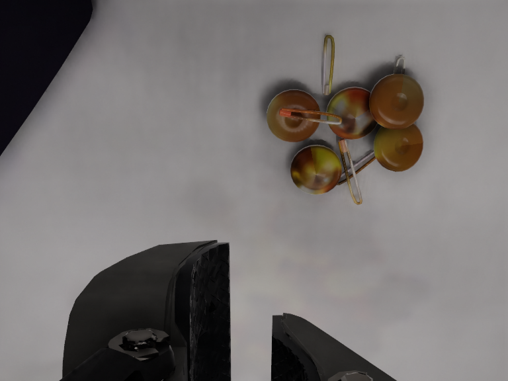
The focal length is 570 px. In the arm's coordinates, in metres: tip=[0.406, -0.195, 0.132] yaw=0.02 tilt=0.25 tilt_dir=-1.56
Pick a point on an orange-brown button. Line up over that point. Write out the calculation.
Orange-brown button: pixel (284, 128)
Going straight down, the gripper lands at: (252, 176)
Offset right in the image ≈ 0.012 m
Offset up in the image ≈ 0.023 m
Image right, in the arm's axes = (cos(yaw), sin(yaw)) = (cos(0.02), sin(0.02)) = (1.000, 0.020)
Image up, in the arm's axes = (-sin(yaw), cos(yaw)) = (-0.020, 1.000)
Move = offset right × image right + offset up × image up = 0.012 × (1.000, 0.020) + 0.023 × (-0.020, 1.000) = (0.012, 0.023) m
New position = tip + move = (0.406, -0.195) + (0.012, 0.023) = (0.418, -0.172) m
Distance to move = √(0.012² + 0.023²) = 0.026 m
Lined up before the move (within 0.02 m)? 0.026 ≥ 0.02, so no
